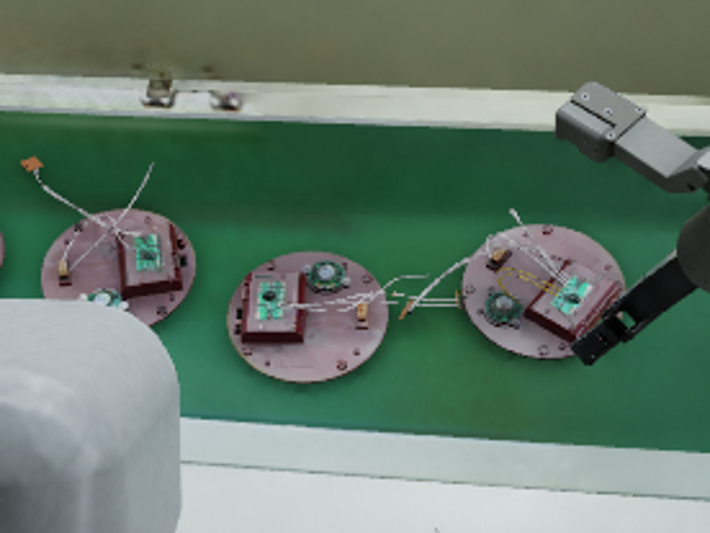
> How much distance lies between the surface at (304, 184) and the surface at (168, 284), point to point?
Straight line: 0.16 metres.
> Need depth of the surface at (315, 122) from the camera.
Maybe 1.68 metres.
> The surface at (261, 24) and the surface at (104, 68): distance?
It's about 0.16 metres.
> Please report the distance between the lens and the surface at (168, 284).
I'd estimate 1.56 metres.
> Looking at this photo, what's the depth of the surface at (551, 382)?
Approximately 1.51 metres.
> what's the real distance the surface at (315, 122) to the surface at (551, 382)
The distance is about 0.33 metres.
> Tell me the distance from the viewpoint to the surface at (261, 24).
I'd estimate 1.65 metres.
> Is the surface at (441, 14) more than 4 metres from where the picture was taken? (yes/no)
no
